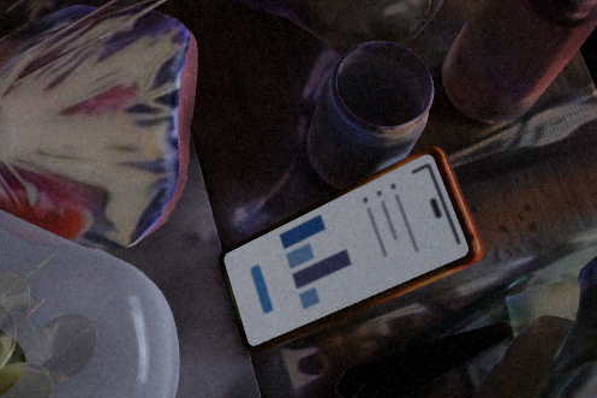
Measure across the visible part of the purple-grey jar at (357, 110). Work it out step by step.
Physical size ≈ 7.0 cm
Edges: (320, 92), (416, 140)
Size in the image = √((416 - 320)² + (140 - 92)²) = 107 px
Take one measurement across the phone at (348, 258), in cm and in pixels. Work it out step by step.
Physical size ≈ 7.7 cm
Edges: (323, 198), (369, 308)
Size in the image = √((369 - 323)² + (308 - 198)²) = 119 px
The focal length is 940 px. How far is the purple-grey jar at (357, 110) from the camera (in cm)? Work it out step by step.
Distance = focal length × physical size / size in the image = 940 × 7.0 / 107 = 61.5 cm
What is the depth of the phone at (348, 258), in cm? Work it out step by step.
Distance = focal length × physical size / size in the image = 940 × 7.7 / 119 = 60.8 cm
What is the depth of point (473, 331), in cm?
63.9
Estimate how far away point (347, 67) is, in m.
0.635
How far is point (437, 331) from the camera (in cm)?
64.7
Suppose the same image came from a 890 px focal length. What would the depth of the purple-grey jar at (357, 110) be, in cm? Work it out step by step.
Distance = focal length × physical size / size in the image = 890 × 7.0 / 107 = 58.2 cm
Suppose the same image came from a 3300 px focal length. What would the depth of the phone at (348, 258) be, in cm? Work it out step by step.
Distance = focal length × physical size / size in the image = 3300 × 7.7 / 119 = 213.5 cm
